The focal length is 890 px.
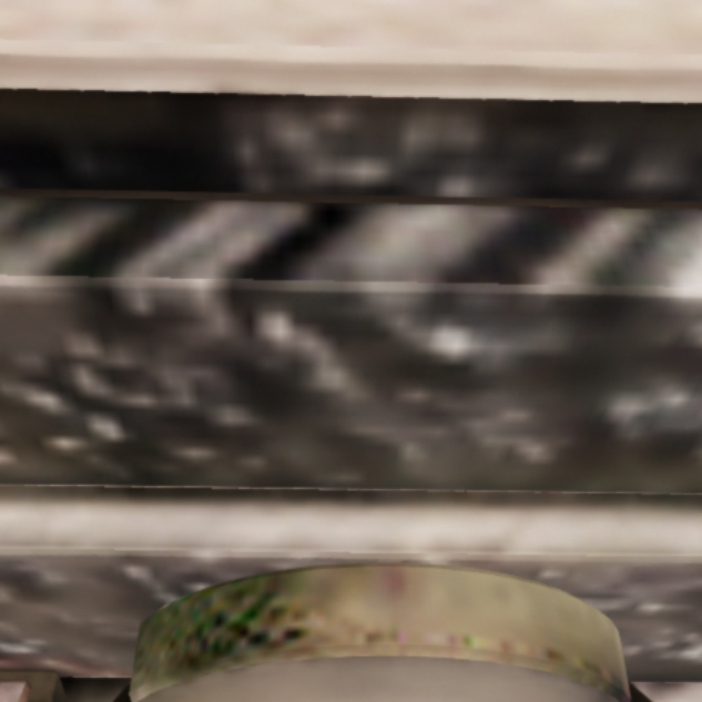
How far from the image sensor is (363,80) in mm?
79

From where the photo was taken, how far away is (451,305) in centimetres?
8.9

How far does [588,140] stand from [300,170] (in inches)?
1.16

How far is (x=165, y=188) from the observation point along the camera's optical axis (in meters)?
0.096

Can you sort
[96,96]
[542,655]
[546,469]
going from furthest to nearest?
[546,469]
[96,96]
[542,655]

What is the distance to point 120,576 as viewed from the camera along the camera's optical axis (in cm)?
12.9

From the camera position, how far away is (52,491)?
5.13 inches

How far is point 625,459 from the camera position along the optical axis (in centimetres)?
10.9

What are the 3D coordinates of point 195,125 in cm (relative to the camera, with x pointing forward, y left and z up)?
(9.1, 1.6, 2.3)

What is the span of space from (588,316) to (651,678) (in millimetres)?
98

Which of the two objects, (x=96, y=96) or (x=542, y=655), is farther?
(x=96, y=96)

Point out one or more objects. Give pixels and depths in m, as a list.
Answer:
- steel washer [462,668]: 0.062 m

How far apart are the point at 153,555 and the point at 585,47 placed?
0.086 m

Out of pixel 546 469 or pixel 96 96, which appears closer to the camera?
pixel 96 96

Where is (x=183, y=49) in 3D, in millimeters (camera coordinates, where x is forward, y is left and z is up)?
(77, 14, 25)

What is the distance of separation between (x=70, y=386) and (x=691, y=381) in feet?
0.222

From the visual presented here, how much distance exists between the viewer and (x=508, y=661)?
0.202 ft

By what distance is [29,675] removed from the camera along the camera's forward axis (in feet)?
0.495
